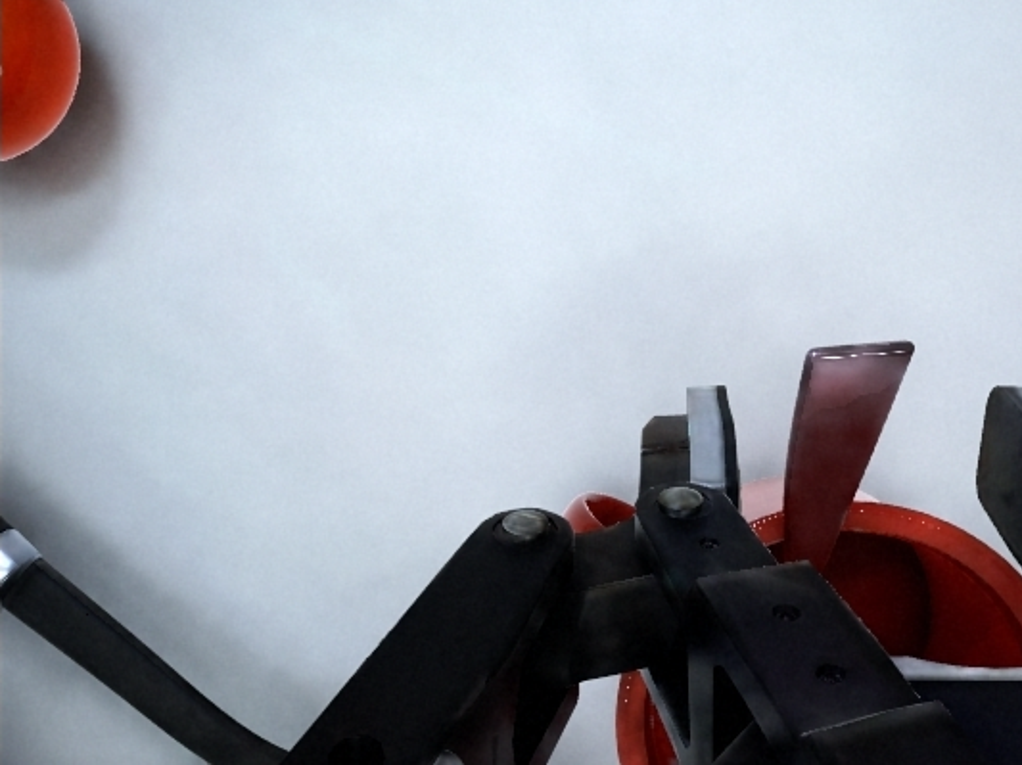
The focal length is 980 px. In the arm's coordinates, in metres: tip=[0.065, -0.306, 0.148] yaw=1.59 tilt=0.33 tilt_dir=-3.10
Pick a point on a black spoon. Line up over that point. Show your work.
Black spoon: pixel (22, 585)
Where the gripper would land: (777, 387)
Offset right in the picture ≈ -0.203 m
Offset up in the picture ≈ -0.050 m
Picture right, in the arm's axes = (cos(yaw), sin(yaw)) = (cos(1.59), sin(1.59)) = (-0.019, 1.000)
Picture up, in the arm's axes = (-sin(yaw), cos(yaw)) = (-1.000, -0.019)
Move = offset right * picture right + offset up * picture up = -0.203 * (-0.019, 1.000) + (-0.050) * (-1.000, -0.019) = (0.054, -0.202) m
Target = tip + move = (0.065, -0.306) + (0.054, -0.202) = (0.119, -0.508) m
Distance to move = sqrt(0.054^2 + (-0.202)^2) = 0.209 m
Already lined up (within 0.02 m)? 0.209 >= 0.02, so no
